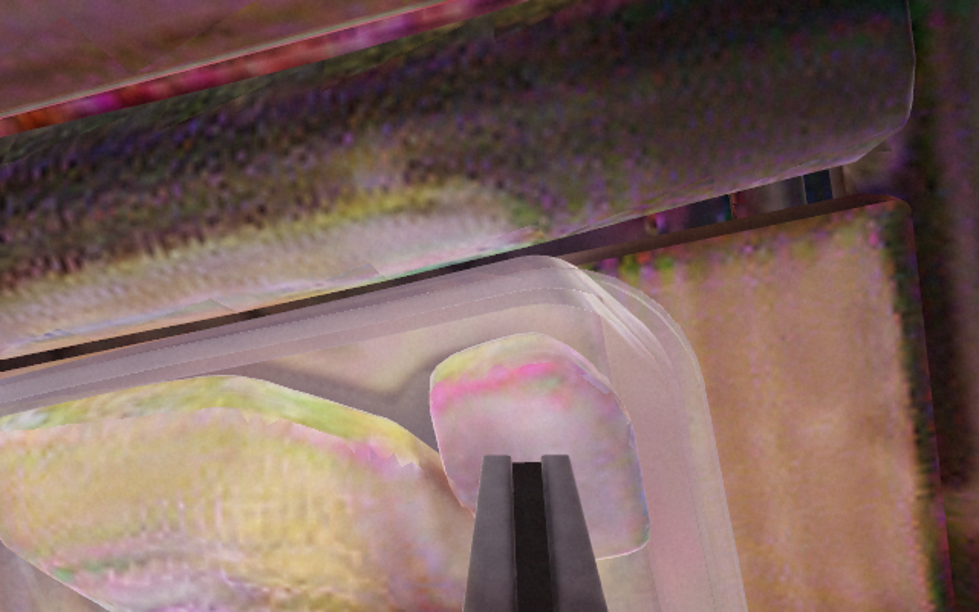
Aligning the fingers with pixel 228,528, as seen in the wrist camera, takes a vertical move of 22 millimeters down.
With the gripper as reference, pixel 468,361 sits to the left.
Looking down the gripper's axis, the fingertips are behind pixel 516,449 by 28 millimeters.
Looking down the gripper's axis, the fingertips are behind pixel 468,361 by 43 millimeters.
